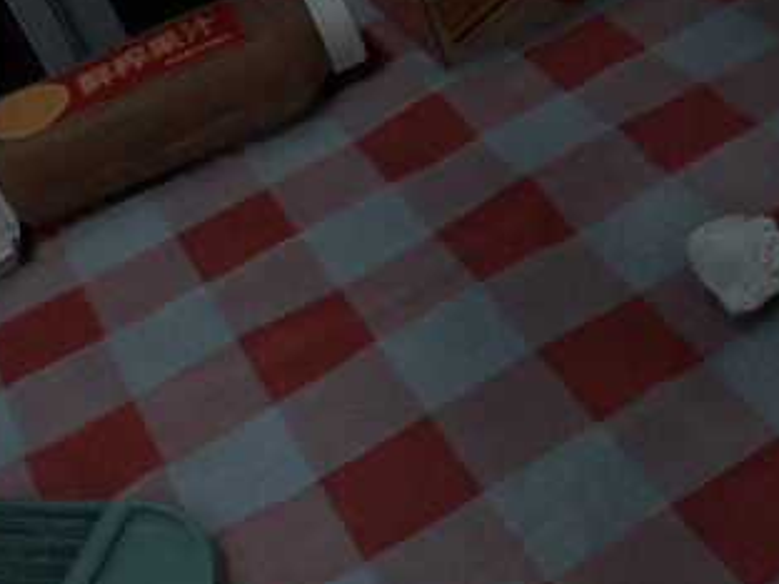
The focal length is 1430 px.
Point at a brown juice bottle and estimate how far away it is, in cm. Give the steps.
Location: (238, 81)
Edge pixels: (127, 42), (181, 164)
Size in the image = √((181 - 127)² + (164 - 42)²) = 133 px
True size ≈ 5.7 cm
Depth = focal length · true size / size in the image = 1430 · 5.7 / 133 = 61.3 cm
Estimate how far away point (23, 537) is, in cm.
44.9
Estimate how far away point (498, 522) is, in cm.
41.9
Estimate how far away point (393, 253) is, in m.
0.527
